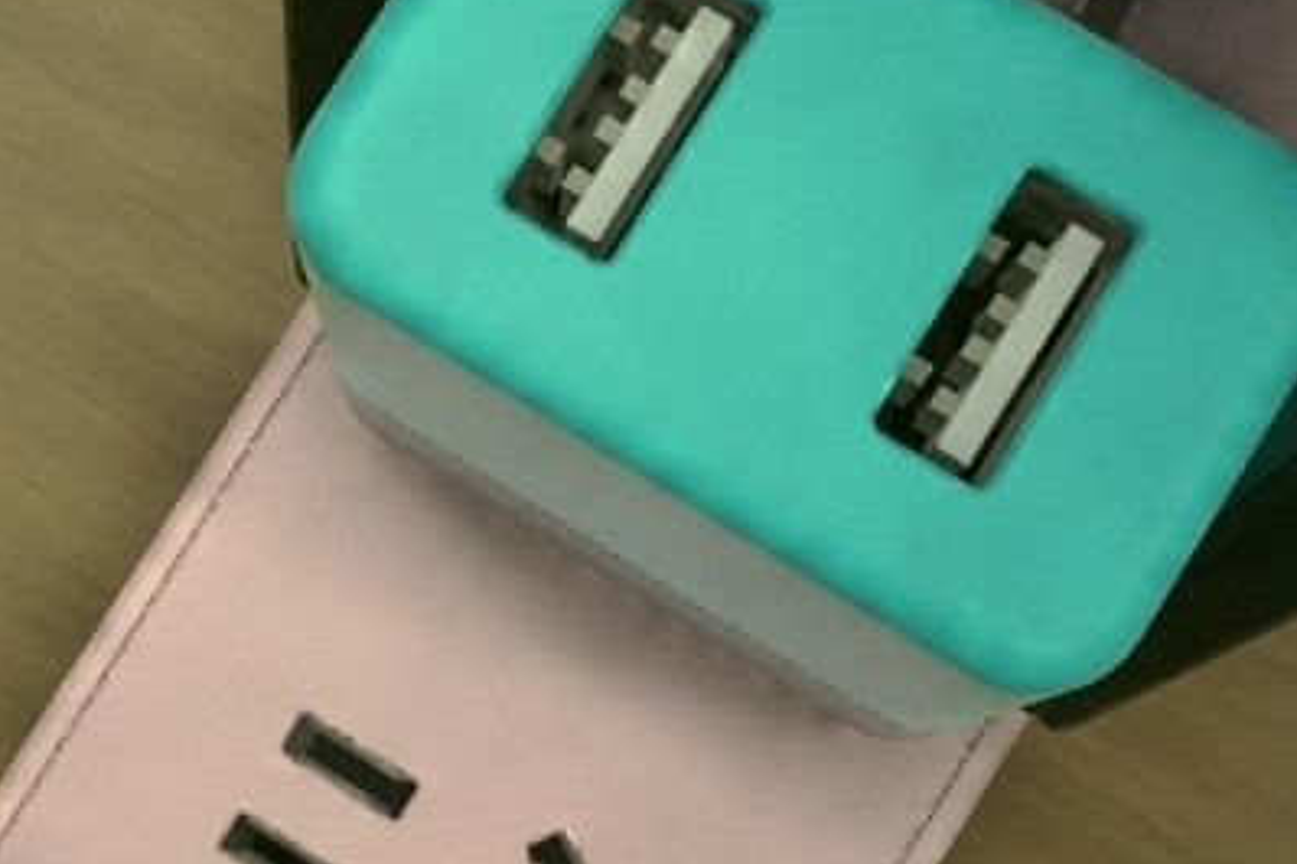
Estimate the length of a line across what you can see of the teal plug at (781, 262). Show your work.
Real span ~ 3.9 cm
Edge pixels: (378, 18), (1208, 521)
Span in pixels = sqrt((1208 - 378)**2 + (521 - 18)**2) = 971 px
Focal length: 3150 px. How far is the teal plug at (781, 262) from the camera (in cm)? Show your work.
Distance = focal length * real span / span in pixels = 3150 * 3.9 / 971 = 12.7 cm
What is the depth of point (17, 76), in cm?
20.3
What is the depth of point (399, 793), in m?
0.190
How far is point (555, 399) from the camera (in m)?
0.128
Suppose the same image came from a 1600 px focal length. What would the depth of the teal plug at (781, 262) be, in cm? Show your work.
Distance = focal length * real span / span in pixels = 1600 * 3.9 / 971 = 6.4 cm
